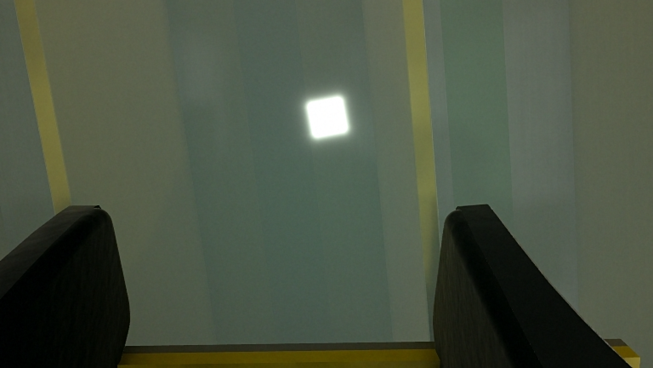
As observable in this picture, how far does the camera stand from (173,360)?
0.293 feet

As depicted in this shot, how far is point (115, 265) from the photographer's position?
0.087 meters

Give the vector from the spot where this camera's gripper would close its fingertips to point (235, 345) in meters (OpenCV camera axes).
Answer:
(-0.006, 0.010, 0.003)

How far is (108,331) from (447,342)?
4.4cm

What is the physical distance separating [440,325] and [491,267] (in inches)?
0.79

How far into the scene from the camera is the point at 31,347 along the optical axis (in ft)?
0.214

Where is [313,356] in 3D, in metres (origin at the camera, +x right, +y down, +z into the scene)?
(-0.002, 0.024, 0.090)

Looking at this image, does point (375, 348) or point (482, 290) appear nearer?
point (482, 290)

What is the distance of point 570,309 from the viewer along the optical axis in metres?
0.064

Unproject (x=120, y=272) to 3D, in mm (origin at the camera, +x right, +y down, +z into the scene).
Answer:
(-28, 12, 89)

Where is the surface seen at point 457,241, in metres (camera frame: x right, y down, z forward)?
(0.016, 0.007, 0.078)

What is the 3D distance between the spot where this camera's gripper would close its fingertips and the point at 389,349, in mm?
19

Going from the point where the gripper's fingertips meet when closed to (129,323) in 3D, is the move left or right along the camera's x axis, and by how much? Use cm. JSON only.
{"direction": "left", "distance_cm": 2.2}

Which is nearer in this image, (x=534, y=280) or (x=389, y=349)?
(x=534, y=280)

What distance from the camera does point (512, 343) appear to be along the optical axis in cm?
6.1

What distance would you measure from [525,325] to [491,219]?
2.0 centimetres

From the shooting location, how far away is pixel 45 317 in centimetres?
6.8

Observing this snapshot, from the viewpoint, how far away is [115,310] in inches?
3.42

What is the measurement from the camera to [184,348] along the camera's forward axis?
0.093 meters

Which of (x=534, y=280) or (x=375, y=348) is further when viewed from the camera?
(x=375, y=348)

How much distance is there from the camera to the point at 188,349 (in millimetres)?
93

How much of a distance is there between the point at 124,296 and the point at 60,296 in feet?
0.066
